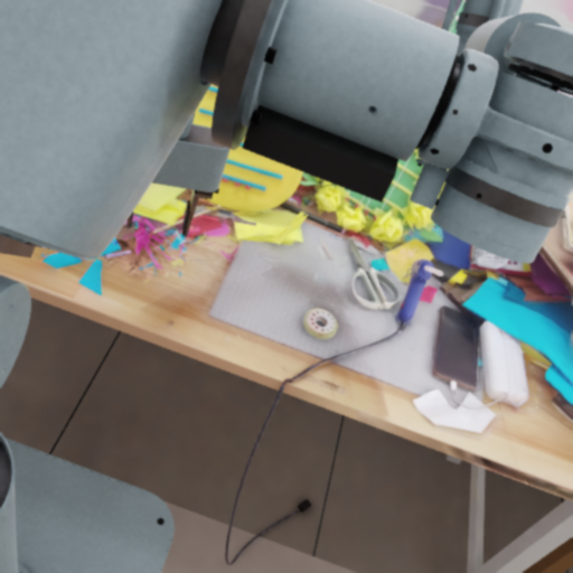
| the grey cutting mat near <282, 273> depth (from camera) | 114.6cm |
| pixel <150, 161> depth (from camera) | 47.8cm |
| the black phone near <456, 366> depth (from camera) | 110.0cm |
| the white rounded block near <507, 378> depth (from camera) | 109.0cm |
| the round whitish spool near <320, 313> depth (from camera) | 108.9cm |
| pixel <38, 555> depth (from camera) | 110.4cm |
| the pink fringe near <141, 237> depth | 108.6cm |
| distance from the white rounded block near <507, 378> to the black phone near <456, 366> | 8.3cm |
